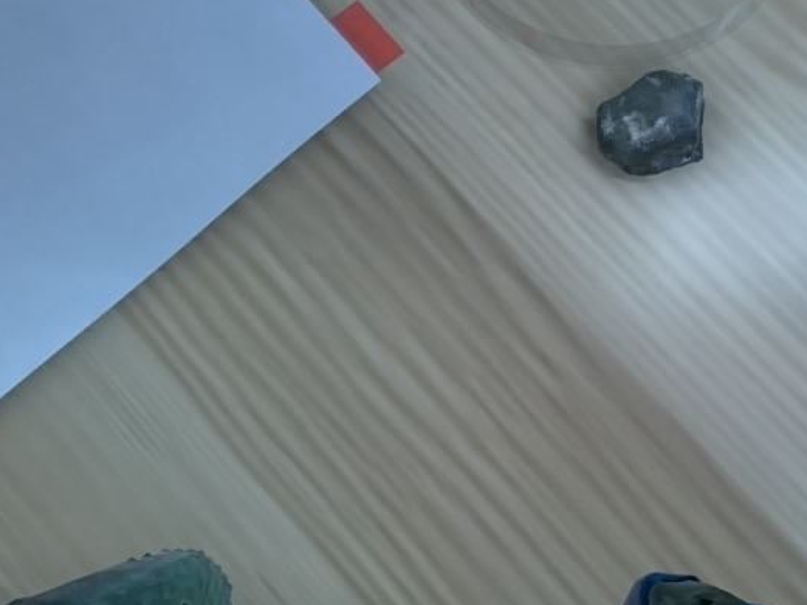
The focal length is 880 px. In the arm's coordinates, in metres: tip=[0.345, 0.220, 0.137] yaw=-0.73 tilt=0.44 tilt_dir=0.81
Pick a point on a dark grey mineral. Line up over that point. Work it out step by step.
Dark grey mineral: at (637, 141)
Spot straight below the gripper: (469, 502)
Offset right in the image ~ 0.040 m
Offset up in the image ~ 0.084 m
Image right, in the arm's axes = (cos(yaw), sin(yaw)) = (cos(-0.73), sin(-0.73)) = (0.745, -0.667)
Image up, in the arm's axes = (-sin(yaw), cos(yaw)) = (0.667, 0.745)
Move = offset right * image right + offset up * image up = 0.040 * (0.745, -0.667) + 0.084 * (0.667, 0.745) = (0.086, 0.036) m
Goal = tip + move = (0.345, 0.220) + (0.086, 0.036) = (0.431, 0.256) m
Length of the move = sqrt(0.086**2 + 0.036**2) = 0.093 m
Lined up before the move (within 0.02 m)? 0.093 >= 0.02, so no
